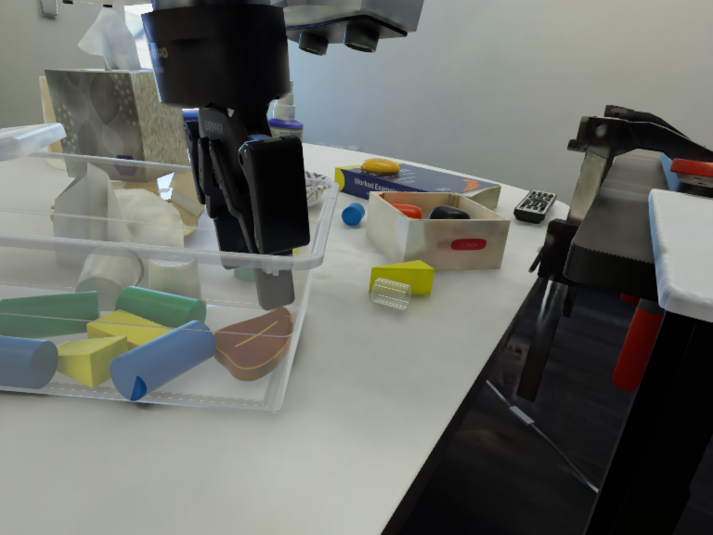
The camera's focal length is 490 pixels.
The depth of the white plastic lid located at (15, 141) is 286 millimetres.
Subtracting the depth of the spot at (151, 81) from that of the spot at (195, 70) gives -349 millimetres.
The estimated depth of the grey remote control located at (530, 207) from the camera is 820 millimetres.
